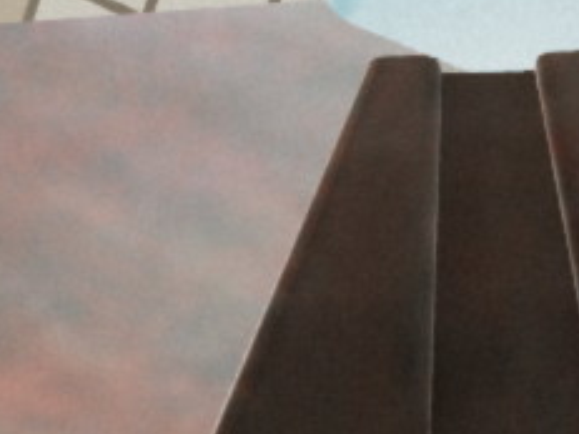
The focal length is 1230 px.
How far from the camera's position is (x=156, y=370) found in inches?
22.62

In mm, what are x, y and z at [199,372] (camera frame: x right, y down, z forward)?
(-41, 73, 588)

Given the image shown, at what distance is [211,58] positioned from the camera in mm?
1215

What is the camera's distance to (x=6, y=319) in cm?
56.8

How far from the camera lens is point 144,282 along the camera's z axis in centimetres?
66.1

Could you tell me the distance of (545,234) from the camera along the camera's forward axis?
0.049 metres

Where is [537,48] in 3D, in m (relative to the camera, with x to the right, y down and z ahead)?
(0.034, -0.023, 0.168)

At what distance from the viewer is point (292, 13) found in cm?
165.9

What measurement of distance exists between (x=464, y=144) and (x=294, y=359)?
0.070ft

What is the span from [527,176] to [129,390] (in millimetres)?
506

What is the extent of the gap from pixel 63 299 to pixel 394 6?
0.455 metres

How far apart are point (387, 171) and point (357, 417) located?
0.75 inches

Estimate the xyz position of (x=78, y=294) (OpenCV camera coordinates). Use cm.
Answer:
(-10.1, 3.8, 61.8)

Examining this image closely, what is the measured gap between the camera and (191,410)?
551 millimetres

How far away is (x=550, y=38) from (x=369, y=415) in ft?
0.437

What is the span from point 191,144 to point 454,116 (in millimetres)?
868

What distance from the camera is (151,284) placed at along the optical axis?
66.2cm

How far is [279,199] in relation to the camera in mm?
882
